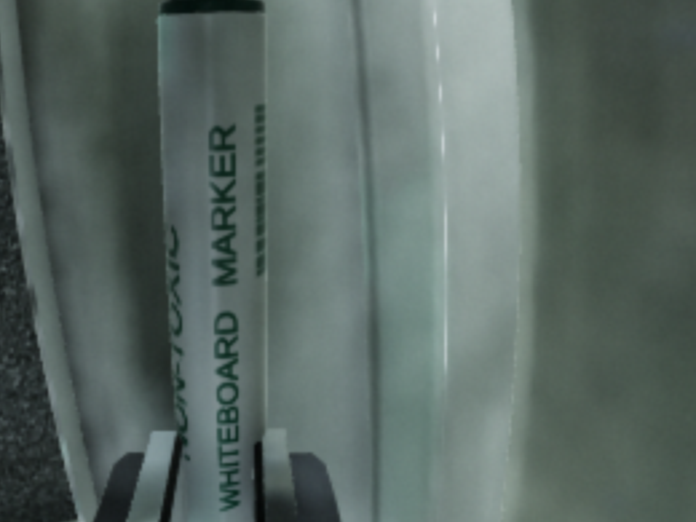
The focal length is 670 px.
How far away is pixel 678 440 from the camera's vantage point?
409 millimetres

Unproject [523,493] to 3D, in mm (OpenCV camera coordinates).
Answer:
(159, 198, 549)

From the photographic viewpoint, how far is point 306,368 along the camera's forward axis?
15.1 centimetres

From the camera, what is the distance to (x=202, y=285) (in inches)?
3.99

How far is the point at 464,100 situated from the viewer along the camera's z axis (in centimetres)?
12.8

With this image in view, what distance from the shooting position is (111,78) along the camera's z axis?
11.6cm

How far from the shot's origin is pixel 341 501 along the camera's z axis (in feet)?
0.539

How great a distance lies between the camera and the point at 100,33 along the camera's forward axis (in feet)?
0.371

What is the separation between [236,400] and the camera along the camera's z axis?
109 millimetres

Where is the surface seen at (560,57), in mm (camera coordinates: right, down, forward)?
(153, -147, 450)

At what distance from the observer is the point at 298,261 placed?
0.145 metres

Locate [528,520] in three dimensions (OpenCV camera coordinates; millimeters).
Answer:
(166, 222, 546)
